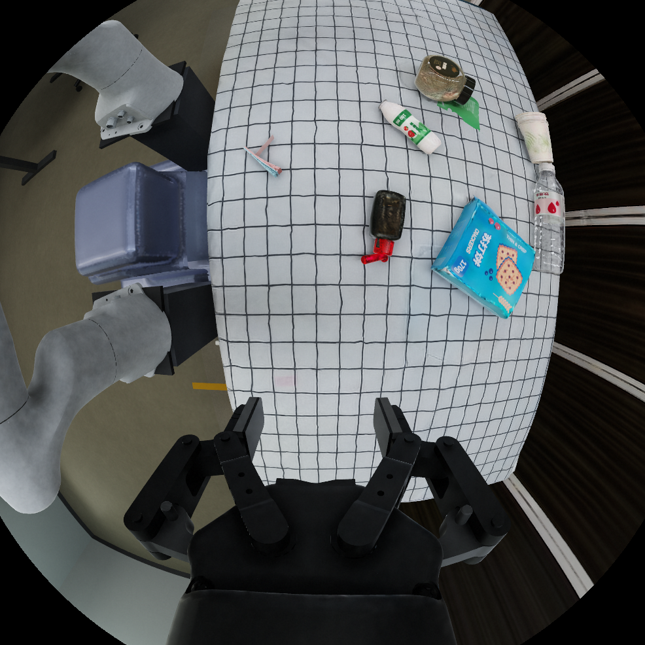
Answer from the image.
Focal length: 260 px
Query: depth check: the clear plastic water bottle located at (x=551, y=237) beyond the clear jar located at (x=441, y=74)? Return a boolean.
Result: True
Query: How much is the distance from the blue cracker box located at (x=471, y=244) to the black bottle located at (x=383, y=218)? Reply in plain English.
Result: Straight-line distance, the blue cracker box located at (x=471, y=244) to the black bottle located at (x=383, y=218): 145 millimeters.
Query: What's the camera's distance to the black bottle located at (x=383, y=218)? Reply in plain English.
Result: In camera coordinates, the black bottle located at (x=383, y=218) has a depth of 348 millimeters.
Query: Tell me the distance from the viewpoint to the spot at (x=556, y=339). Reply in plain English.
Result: The camera is separated from the spot at (x=556, y=339) by 778 millimeters.
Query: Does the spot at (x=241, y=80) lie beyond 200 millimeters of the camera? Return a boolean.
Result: True
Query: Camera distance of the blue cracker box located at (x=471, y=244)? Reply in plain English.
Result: The image puts the blue cracker box located at (x=471, y=244) at a depth of 340 millimeters.
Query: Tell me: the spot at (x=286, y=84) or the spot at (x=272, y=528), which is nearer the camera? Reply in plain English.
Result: In the comparison between the spot at (x=286, y=84) and the spot at (x=272, y=528), the closer to the camera is the spot at (x=272, y=528).
